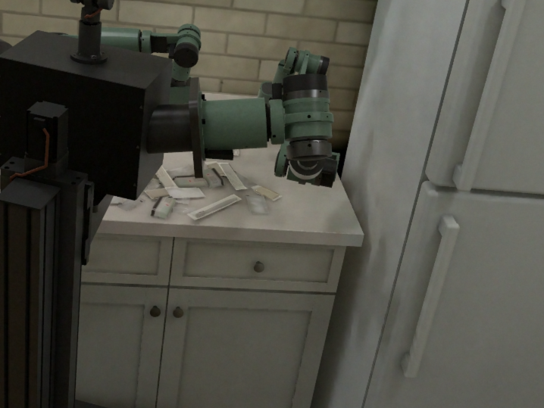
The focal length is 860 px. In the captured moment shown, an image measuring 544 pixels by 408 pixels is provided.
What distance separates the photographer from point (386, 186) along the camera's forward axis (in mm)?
2142

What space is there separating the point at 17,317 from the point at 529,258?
1119 millimetres

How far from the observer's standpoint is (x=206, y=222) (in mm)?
2132

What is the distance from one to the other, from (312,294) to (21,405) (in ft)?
3.026

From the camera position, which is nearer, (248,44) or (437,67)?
(437,67)

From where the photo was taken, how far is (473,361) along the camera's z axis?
2079 millimetres

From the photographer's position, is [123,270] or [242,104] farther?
[123,270]

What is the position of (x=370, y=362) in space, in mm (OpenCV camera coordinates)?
(247, 397, 2154)

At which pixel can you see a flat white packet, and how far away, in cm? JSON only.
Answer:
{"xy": [182, 191], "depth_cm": 223.1}

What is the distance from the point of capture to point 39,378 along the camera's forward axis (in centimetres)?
157.6

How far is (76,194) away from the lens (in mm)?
1460

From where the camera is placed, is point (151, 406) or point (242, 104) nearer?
point (242, 104)

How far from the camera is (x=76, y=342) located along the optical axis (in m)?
1.666

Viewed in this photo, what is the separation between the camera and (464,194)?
185.1 cm

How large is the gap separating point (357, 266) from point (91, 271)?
0.709 m

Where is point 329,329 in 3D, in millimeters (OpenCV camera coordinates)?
(173, 380, 2608)

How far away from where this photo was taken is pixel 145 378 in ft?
7.815

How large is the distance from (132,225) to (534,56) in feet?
3.281
